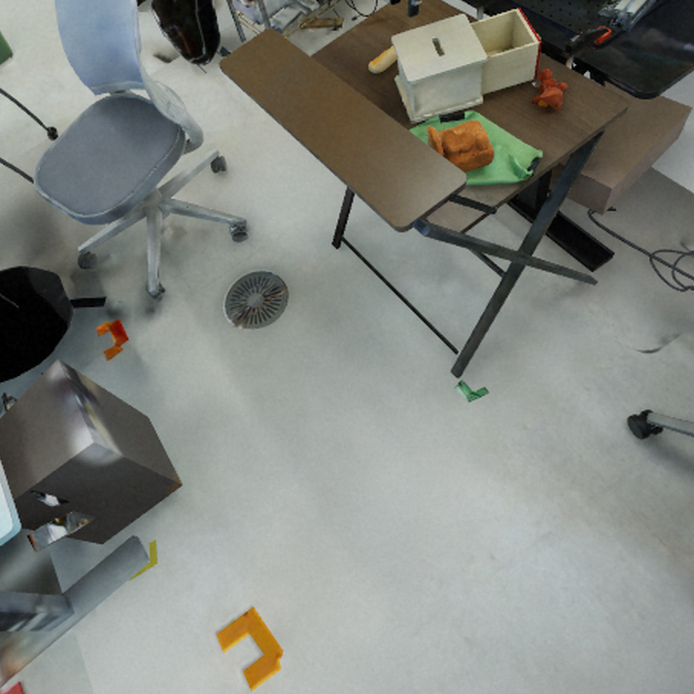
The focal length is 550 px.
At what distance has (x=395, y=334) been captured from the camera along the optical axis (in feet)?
5.682

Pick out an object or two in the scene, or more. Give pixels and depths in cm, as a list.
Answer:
- light chair (95, 152): 164.4 cm
- white wooden box (494, 61): 105.8 cm
- grey office chair (647, 424): 146.0 cm

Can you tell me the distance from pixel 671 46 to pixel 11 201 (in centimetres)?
241.9

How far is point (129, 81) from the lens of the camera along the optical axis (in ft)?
5.547

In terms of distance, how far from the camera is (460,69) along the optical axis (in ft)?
3.404

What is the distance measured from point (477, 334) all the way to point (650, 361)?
47.6cm

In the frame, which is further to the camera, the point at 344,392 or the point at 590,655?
the point at 344,392

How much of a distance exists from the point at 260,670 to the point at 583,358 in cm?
116.5

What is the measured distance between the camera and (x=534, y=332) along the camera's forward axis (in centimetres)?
166.9

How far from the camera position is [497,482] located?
4.972 ft

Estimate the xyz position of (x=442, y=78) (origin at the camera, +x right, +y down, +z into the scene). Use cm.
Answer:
(18.4, -52.1, 105.6)

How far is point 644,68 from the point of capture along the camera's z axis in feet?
3.544

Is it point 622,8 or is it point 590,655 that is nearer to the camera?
point 622,8

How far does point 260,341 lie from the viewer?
1791 mm

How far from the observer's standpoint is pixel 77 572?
1.570 m

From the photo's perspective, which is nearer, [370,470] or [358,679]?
[358,679]

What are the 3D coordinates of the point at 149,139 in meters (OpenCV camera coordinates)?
(-0.617, -0.645, 1.627)

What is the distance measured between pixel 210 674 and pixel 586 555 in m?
0.954
